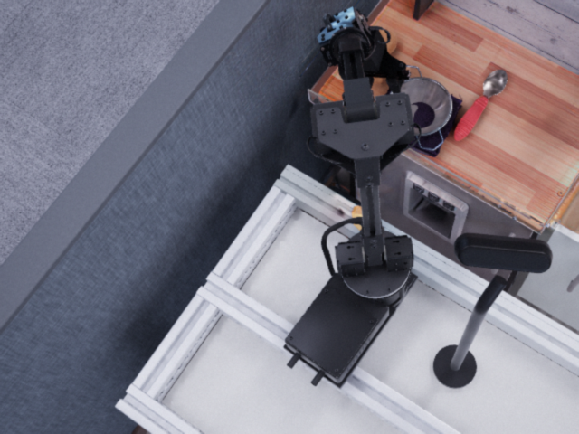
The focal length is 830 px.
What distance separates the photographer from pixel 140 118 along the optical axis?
1.060 metres

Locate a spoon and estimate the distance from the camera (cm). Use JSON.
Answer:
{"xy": [497, 84], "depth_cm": 125.0}

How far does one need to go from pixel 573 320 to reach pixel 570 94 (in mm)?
540

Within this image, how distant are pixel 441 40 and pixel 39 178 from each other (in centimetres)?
104.0

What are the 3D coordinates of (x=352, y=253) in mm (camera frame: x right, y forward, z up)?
(79, 1043, -46)

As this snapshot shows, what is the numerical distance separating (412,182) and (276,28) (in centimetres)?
34.9

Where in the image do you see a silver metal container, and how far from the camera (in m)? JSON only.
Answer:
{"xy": [442, 114], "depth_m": 1.225}

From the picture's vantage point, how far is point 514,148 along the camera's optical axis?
121.4 cm

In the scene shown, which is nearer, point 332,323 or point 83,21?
point 332,323

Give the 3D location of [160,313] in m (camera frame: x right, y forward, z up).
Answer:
(-0.220, 1.407, -0.164)

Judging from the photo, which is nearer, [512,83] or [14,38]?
[512,83]

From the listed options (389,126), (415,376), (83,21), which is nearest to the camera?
(389,126)

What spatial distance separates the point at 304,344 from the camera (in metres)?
1.090

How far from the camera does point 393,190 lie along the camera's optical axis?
4.833ft

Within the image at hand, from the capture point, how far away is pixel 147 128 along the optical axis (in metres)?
1.054

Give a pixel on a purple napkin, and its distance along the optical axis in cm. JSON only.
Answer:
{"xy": [421, 118], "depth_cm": 123.5}

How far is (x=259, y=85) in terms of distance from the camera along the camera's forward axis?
48.76 inches

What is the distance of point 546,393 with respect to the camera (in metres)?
1.141

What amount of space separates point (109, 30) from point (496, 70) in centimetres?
109.9

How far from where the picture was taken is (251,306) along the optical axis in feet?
3.896
